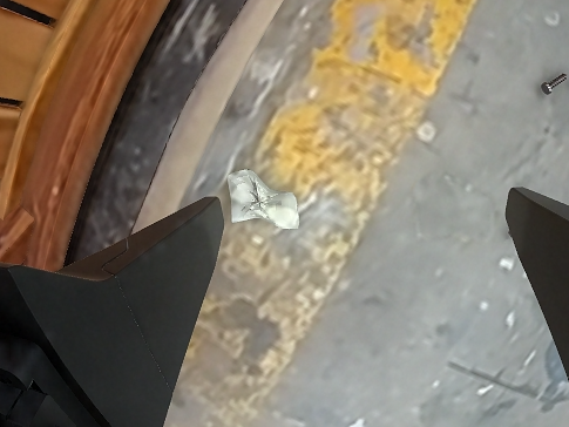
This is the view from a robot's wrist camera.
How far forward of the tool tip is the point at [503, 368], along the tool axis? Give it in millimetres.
I'd say 34 millimetres.
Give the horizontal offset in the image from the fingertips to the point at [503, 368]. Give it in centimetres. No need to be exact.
My estimate is 10 centimetres right.
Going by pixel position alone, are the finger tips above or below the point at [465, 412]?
In the 2D image, the finger tips are above the point at [465, 412].
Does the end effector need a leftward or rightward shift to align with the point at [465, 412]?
Confirmed: right.
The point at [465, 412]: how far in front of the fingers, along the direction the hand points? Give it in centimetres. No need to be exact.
2 centimetres in the pointing direction.
